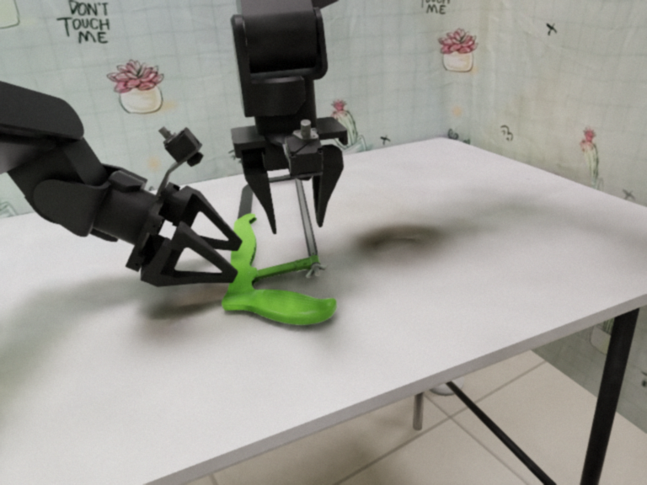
Prompt: Report the point-to-point distance between the dark grey saw blade at pixel (x=300, y=193) and the point at (x=499, y=295).
A) 63.0 centimeters
B) 36.8 centimeters
C) 184.2 centimeters
D) 107.7 centimeters
Response: B) 36.8 centimeters

Prompt: Which is further off, the point at (x=131, y=289) or the dark grey saw blade at pixel (x=300, y=193)?
A) the point at (x=131, y=289)
B) the dark grey saw blade at pixel (x=300, y=193)
Response: B) the dark grey saw blade at pixel (x=300, y=193)

Prompt: Depth-wise, which is further back, the point at (x=585, y=247) or the point at (x=499, y=295)?
A) the point at (x=499, y=295)
B) the point at (x=585, y=247)
Response: B) the point at (x=585, y=247)

Prompt: From where this photo was taken, how far away is the point at (x=522, y=365)?
A) 75.6 centimeters
B) 148.2 centimeters
C) 38.6 centimeters
Response: B) 148.2 centimeters

Prompt: Is the point at (x=598, y=463) more in the foreground than the point at (x=29, y=423)?
A) No
B) Yes
Response: A) No

Prompt: Say how far the point at (x=585, y=247) is from the point at (x=29, y=423).
A) 104.3 centimeters
B) 58.0 centimeters
C) 187.6 centimeters
Response: B) 58.0 centimeters

Prompt: What's the depth of the point at (x=312, y=362) in this frame?
A) 68.9 centimeters
B) 42.0 centimeters
Response: B) 42.0 centimeters

